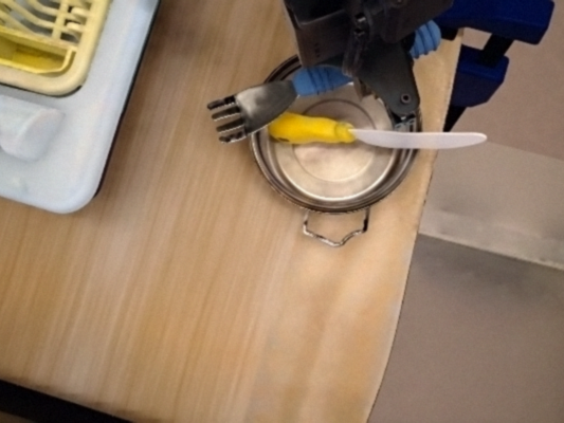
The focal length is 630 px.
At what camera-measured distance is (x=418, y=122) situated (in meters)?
0.366

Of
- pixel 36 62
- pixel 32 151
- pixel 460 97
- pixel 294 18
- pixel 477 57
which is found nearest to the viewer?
pixel 294 18

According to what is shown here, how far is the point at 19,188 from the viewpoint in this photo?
0.326 meters

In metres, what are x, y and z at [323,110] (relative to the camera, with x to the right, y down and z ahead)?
(0.026, -0.064, 0.403)

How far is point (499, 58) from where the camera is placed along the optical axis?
1.412ft

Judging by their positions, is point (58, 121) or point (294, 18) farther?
point (58, 121)

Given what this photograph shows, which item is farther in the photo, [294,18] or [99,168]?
[99,168]

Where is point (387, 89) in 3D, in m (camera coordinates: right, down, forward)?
(0.047, -0.055, 0.283)

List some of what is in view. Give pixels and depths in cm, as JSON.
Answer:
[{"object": "knife", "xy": [304, 129], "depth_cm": 36.8}, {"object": "yellow dish rack", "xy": [18, 55], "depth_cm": 37.4}, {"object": "blue handled fork", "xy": [270, 96], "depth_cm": 35.3}]

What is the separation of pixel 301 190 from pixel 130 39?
0.137 m

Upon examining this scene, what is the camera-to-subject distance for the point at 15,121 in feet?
1.019

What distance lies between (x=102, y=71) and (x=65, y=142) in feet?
0.138

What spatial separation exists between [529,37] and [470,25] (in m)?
0.035

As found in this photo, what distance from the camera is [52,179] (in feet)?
1.067

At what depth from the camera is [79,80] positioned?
1.083ft

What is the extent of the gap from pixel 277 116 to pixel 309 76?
0.093ft

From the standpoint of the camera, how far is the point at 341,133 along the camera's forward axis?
358 millimetres

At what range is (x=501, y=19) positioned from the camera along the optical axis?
1.198 feet
